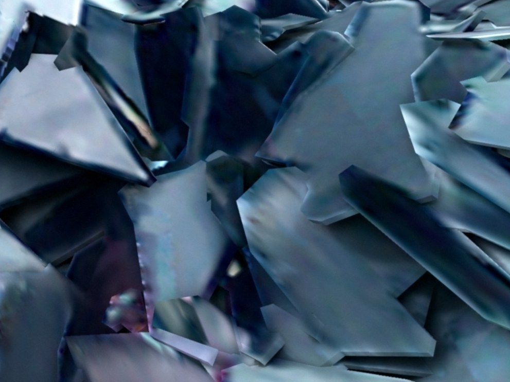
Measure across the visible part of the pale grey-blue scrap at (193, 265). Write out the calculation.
Physical span ~ 2.4 cm
Opposite edges: (141, 277), (233, 256)
Apparent span = sqrt((233 - 141)**2 + (277 - 256)**2) = 94 px
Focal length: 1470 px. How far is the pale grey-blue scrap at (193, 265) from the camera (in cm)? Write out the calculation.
Depth = focal length * physical span / apparent span = 1470 * 2.4 / 94 = 37.5 cm
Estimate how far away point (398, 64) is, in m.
0.357
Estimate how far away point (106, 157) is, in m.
0.382
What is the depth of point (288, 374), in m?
0.327
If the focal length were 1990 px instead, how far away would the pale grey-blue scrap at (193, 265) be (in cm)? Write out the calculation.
Depth = focal length * physical span / apparent span = 1990 * 2.4 / 94 = 50.8 cm
